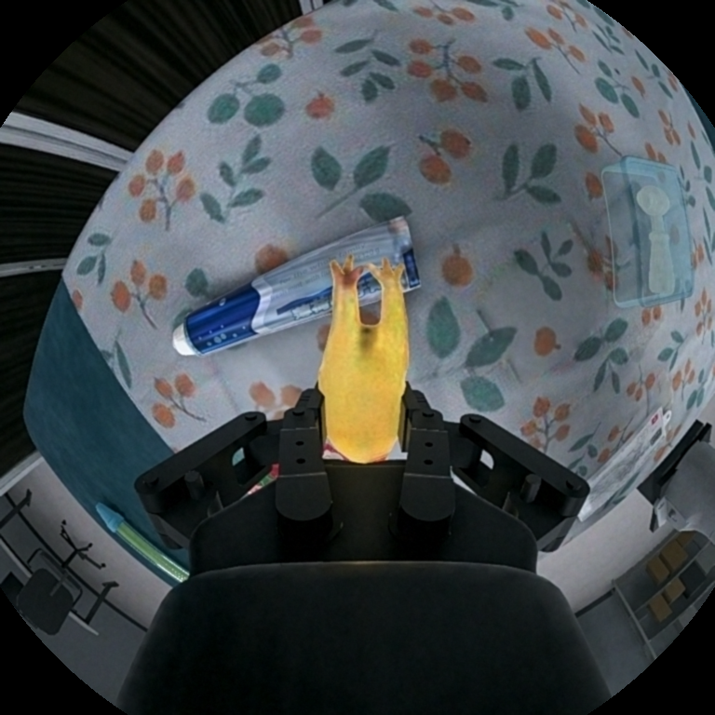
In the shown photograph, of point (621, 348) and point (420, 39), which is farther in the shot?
point (621, 348)

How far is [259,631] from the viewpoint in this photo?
0.055ft

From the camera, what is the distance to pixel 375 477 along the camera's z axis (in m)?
0.08

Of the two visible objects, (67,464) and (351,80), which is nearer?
(351,80)

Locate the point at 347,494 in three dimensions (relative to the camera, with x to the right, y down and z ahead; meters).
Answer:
(-0.003, 0.035, 0.069)

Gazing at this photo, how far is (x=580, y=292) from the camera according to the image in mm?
200

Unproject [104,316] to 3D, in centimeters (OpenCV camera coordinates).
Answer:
(-25.3, -4.1, 21.4)

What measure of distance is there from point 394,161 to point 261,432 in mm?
196

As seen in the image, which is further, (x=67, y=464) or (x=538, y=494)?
(x=67, y=464)

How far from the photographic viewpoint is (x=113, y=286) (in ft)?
0.68

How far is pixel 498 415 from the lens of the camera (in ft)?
0.77

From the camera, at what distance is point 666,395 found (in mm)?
227

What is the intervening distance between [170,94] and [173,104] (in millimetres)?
32

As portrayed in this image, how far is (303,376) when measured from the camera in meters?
0.23

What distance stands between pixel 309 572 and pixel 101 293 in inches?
12.68

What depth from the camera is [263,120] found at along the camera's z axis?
0.17m

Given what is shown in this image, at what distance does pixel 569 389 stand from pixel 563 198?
6.81 inches
